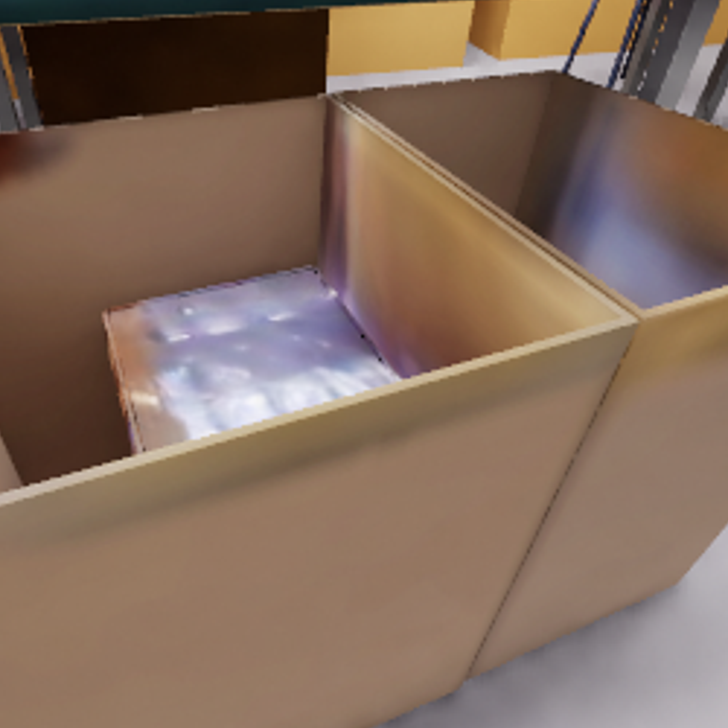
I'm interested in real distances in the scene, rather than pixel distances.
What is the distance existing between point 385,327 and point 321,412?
1.334 feet

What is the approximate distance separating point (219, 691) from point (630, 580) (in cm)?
58.3

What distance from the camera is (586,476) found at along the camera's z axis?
57.9 centimetres

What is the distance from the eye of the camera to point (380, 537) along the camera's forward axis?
0.470m

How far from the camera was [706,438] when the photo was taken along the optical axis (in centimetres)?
64.9

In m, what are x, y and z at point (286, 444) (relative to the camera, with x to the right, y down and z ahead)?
(-0.047, 0.046, 0.347)

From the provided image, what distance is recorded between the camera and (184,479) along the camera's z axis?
0.326 metres

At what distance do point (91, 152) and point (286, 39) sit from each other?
1436 millimetres

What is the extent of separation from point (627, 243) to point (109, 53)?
157.2 centimetres

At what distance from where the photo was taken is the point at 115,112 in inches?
71.38

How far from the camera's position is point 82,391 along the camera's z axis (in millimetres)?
844

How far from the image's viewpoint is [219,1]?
58.9cm

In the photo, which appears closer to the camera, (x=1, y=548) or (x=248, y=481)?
(x=1, y=548)

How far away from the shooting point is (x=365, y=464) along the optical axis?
39.7 centimetres

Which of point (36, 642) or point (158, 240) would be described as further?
point (158, 240)

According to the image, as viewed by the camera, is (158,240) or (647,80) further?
(647,80)

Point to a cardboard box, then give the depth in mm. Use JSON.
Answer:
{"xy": [671, 214], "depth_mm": 798}

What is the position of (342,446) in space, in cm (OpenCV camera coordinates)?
(-1.7, 5.0, 37.4)
